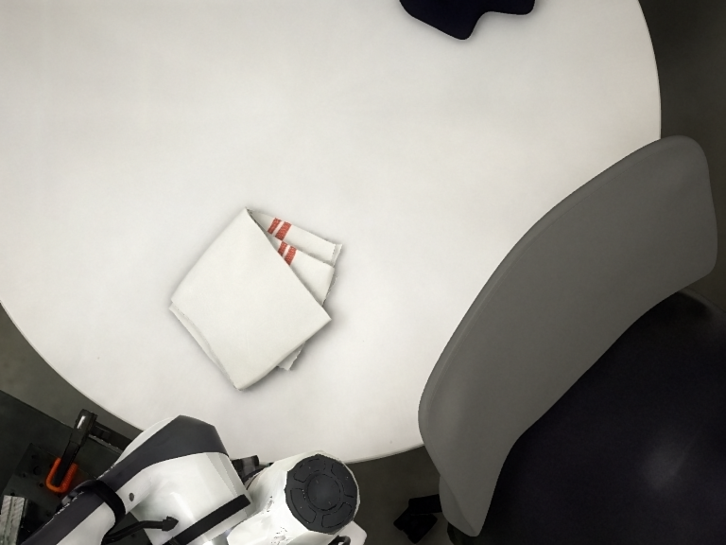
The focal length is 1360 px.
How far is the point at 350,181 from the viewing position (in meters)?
1.73

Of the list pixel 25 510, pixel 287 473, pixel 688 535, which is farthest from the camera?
pixel 688 535

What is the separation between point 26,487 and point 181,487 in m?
0.54

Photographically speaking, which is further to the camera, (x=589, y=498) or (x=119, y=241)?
(x=589, y=498)

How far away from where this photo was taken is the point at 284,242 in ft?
5.56

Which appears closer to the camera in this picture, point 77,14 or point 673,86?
point 77,14

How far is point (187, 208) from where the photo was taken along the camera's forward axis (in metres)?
1.73

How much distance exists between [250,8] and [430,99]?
269 millimetres

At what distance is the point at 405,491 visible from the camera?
7.791 ft

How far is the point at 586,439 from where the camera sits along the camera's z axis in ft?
6.28

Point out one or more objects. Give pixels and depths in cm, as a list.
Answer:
- white towel (264, 310): 166.7 cm

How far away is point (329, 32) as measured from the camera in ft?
5.82

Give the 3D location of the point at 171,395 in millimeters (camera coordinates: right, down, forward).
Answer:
(-236, 152, 1681)

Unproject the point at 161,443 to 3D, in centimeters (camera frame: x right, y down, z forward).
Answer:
(-17.4, 14.7, 117.4)

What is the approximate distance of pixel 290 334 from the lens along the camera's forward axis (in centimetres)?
165.7

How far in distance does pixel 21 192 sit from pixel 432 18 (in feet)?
1.88

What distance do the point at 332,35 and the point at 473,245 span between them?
334mm

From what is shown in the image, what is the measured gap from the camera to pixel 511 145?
1727 millimetres
